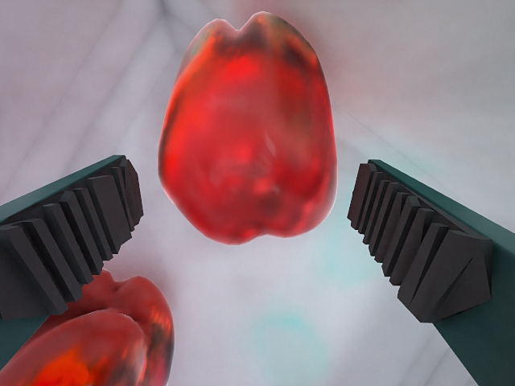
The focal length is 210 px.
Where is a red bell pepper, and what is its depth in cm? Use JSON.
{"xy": [265, 170], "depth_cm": 6.7}
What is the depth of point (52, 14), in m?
0.073
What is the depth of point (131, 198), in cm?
7.4
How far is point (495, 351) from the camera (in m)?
0.036
